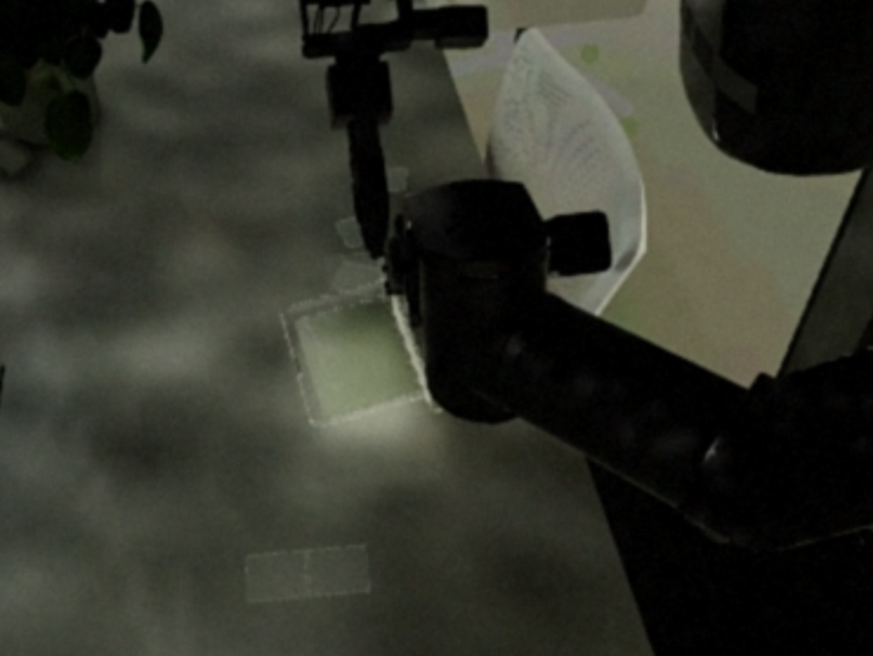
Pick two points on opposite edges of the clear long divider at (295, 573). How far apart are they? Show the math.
Actual size ≈ 10.7 cm
Edge pixels: (245, 578), (367, 568)
Apparent size = √((367 − 245)² + (578 − 568)²) = 122 px
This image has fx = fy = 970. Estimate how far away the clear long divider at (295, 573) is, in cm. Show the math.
Depth = focal length × actual size ÷ apparent size = 970 × 10.7 ÷ 122 = 85.1 cm
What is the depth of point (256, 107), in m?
1.332
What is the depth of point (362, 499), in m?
0.923
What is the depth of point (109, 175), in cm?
122.8
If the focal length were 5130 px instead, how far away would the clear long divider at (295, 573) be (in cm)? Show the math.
Depth = focal length × actual size ÷ apparent size = 5130 × 10.7 ÷ 122 = 449.9 cm
